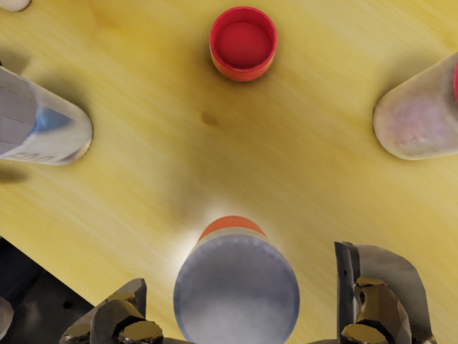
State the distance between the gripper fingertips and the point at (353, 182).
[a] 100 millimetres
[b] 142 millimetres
[b]
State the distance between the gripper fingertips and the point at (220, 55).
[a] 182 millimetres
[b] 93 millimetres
[a]
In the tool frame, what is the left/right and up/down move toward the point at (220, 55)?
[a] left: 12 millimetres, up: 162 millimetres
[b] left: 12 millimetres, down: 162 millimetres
[a]
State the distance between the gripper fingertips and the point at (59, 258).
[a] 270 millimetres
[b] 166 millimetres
[b]
